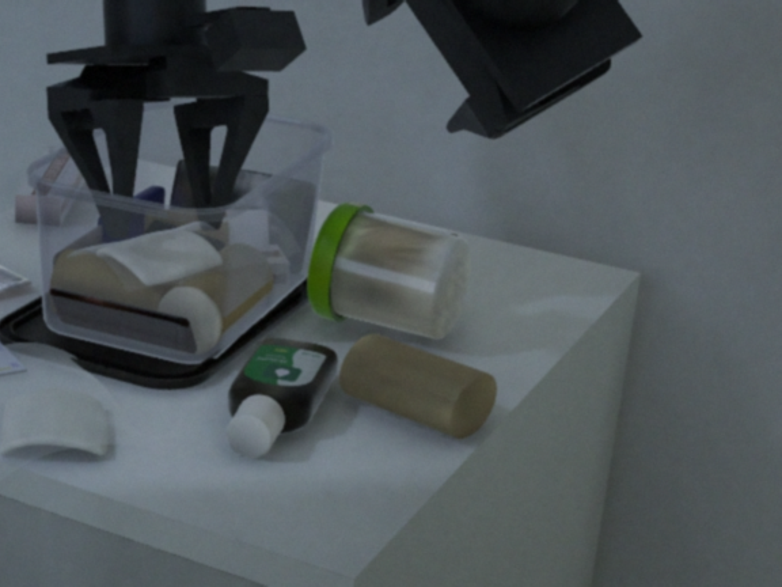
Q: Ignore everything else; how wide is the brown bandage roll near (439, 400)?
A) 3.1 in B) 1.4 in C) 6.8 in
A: B) 1.4 in
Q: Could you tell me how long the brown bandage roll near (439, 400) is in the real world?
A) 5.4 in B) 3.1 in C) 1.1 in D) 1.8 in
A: B) 3.1 in
